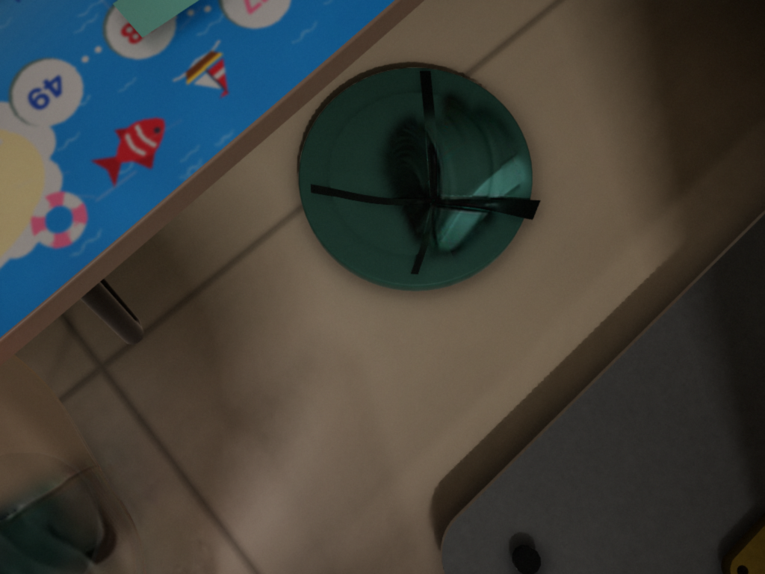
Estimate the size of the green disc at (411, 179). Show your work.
Real span: about 16.7 cm
Opposite edges: (305, 215), (526, 142)
Span in pixels = sqrt((526 - 305)^2 + (215 - 142)^2) = 233 px
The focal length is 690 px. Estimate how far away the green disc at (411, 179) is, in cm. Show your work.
Depth = focal length * real span / span in pixels = 690 * 16.7 / 233 = 49.5 cm
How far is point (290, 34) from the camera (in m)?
0.203
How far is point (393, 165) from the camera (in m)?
0.492
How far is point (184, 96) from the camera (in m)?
0.200
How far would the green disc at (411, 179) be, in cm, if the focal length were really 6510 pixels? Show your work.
Depth = focal length * real span / span in pixels = 6510 * 16.7 / 233 = 466.6 cm
